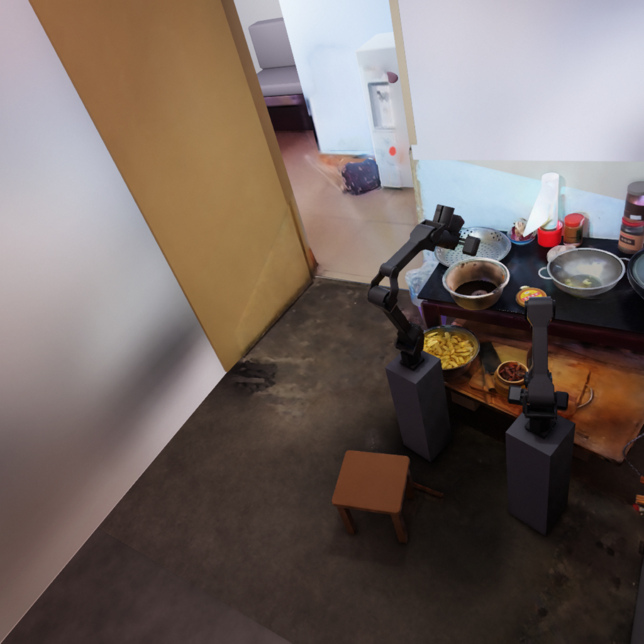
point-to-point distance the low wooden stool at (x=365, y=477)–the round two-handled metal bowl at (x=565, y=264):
1.1 m.
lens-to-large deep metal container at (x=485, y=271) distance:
2.1 m.
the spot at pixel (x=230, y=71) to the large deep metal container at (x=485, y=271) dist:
1.4 m.
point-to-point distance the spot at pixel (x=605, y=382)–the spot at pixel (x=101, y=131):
2.0 m.
